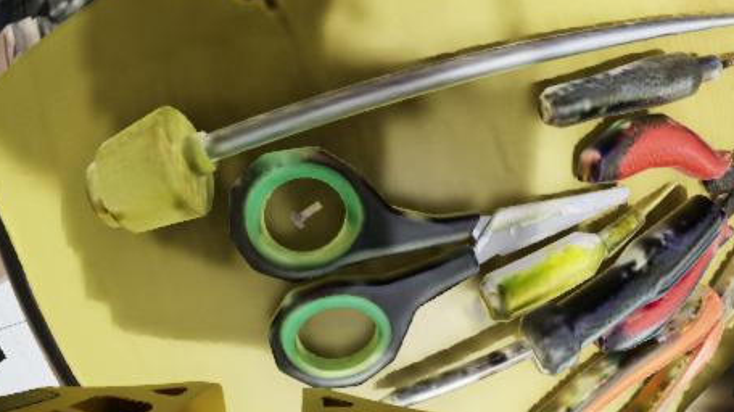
Lining my fingers up with the scissors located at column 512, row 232 takes a sideways move of 6.6 cm to the right.
The planar move that aligns the end effector with the red handled pliers located at column 610, row 163 is 9.6 cm to the right and 5.3 cm up.
The fingertips lie closer to one of the yellow handled screwdriver located at column 525, row 279 and the black handled screwdriver located at column 675, row 235: the yellow handled screwdriver.
In this image, the orange handled pliers located at column 594, row 388 sit on the gripper's right.
To be in line with the thin black screwdriver located at column 647, row 76, the fingertips should slide 11.0 cm to the right.
To center on the spot at column 350, row 87, the arm must translate right.
In the wrist camera view, aligning the jaws with the spot at column 148, row 221 takes a move of 2.8 cm to the left and 3.8 cm up.
